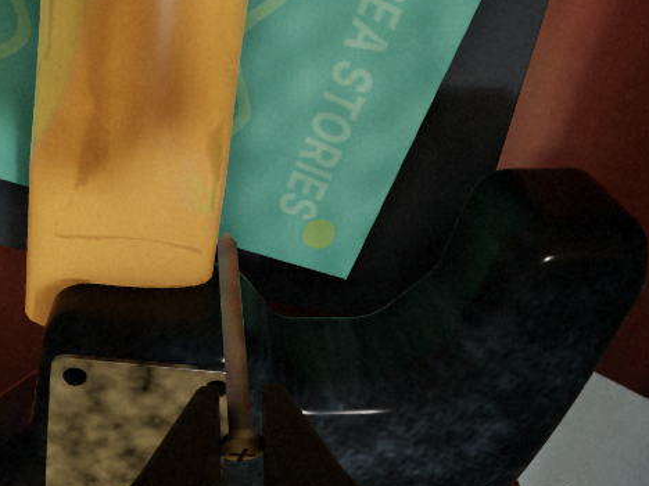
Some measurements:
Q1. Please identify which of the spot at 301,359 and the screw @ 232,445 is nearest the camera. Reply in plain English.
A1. Pretty sure it's the screw @ 232,445.

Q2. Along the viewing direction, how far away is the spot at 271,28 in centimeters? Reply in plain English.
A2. I'd say 20.0 cm.

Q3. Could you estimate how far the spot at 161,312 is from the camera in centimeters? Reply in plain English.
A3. The spot at 161,312 sits about 19.3 cm away.

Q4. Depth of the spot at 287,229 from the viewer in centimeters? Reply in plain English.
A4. Roughly 23.0 cm.

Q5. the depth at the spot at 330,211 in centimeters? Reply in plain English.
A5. It's roughly 23.0 cm from the lens.

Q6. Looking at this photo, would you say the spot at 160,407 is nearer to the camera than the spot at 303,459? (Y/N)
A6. N.

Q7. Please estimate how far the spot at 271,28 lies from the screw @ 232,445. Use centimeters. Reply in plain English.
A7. It's about 13.1 cm.

